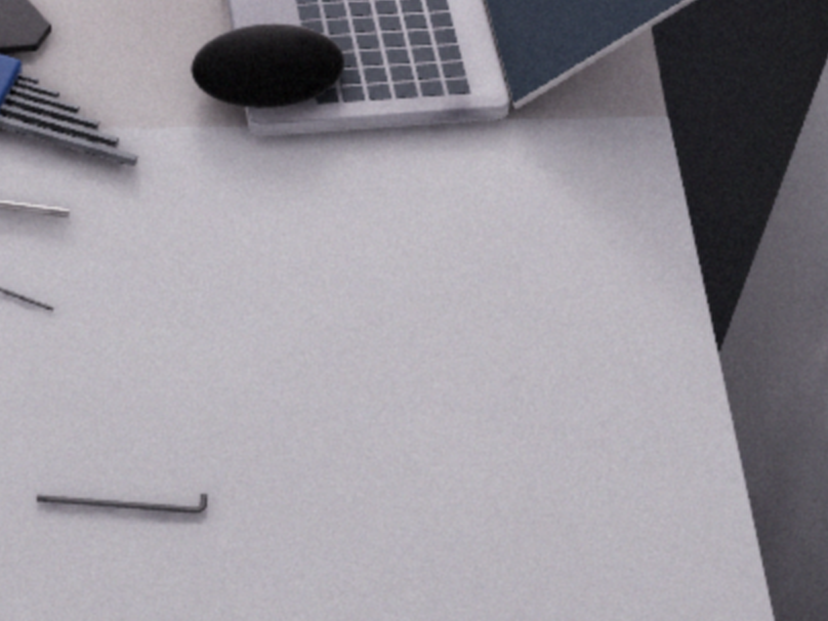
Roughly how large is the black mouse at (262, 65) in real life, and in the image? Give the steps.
Real size ≈ 10.2 cm
Opposite edges: (191, 65), (343, 65)
Apparent size = 343 - 191 = 152 px
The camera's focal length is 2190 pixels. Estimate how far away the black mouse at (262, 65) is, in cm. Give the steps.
Depth = focal length · real size / apparent size = 2190 · 10.2 / 152 = 147.0 cm
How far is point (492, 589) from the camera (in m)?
1.281
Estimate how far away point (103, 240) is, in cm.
140.9
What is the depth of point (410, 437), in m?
1.337
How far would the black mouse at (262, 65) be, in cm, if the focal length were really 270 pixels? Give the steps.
Depth = focal length · real size / apparent size = 270 · 10.2 / 152 = 18.1 cm
